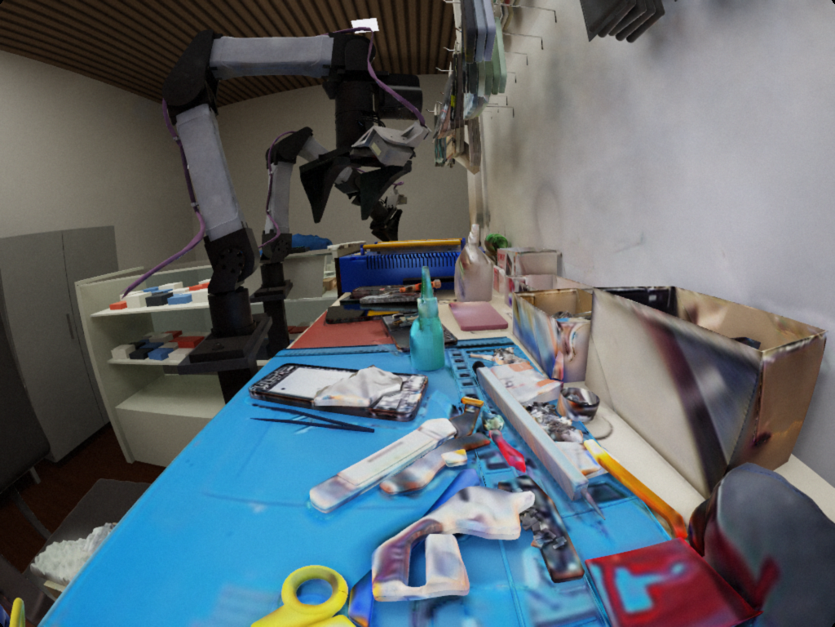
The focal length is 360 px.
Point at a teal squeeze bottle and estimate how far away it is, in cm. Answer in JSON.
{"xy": [428, 325], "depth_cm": 35.1}
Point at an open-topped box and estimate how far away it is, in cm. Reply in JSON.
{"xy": [697, 416], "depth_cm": 15.7}
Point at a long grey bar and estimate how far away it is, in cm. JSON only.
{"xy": [514, 411], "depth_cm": 24.1}
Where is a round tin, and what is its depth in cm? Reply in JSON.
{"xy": [580, 406], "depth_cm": 23.9}
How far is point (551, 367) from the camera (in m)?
0.321
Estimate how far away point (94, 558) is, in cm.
10.2
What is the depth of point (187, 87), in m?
0.345
